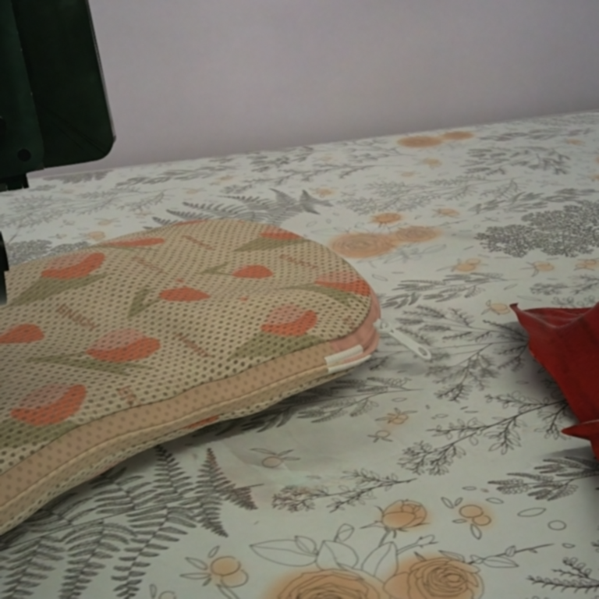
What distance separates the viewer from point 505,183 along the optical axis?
2.403 ft

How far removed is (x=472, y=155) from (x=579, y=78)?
209mm

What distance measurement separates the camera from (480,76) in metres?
0.909

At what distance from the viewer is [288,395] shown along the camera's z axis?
413mm

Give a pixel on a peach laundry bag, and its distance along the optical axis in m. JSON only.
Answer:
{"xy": [175, 349], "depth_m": 0.399}

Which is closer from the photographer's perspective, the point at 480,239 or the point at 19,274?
the point at 19,274

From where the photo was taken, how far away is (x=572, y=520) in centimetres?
35.2

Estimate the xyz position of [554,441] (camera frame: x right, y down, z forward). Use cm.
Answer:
(11.0, 6.1, 40.2)

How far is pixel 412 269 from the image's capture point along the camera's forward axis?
0.584 metres

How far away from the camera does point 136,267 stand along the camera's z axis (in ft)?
1.445

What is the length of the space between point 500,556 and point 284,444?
11.2 centimetres

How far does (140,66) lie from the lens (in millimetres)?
821

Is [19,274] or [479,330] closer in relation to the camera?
[19,274]

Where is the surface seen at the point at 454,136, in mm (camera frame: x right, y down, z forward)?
(145, -153, 872)

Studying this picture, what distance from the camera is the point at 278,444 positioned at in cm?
41.0

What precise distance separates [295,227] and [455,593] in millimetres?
381

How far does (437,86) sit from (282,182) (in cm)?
23.0

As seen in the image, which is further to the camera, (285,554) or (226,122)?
(226,122)
